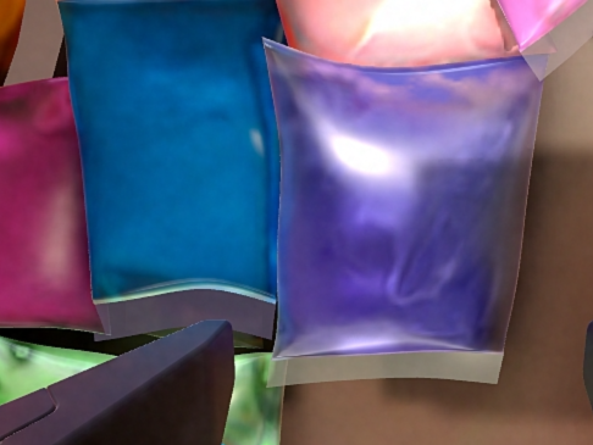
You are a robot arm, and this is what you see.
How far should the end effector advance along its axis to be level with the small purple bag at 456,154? around 1.5 inches
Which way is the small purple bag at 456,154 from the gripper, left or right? right
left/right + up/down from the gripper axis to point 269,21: left: 1.1 inches and up: 2.0 inches
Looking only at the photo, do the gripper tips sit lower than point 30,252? yes
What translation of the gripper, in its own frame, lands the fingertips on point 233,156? left: 1.4 inches, up: 0.9 inches and forward: 1.9 inches
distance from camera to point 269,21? around 5.7 inches
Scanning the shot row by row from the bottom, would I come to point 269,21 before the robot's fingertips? no
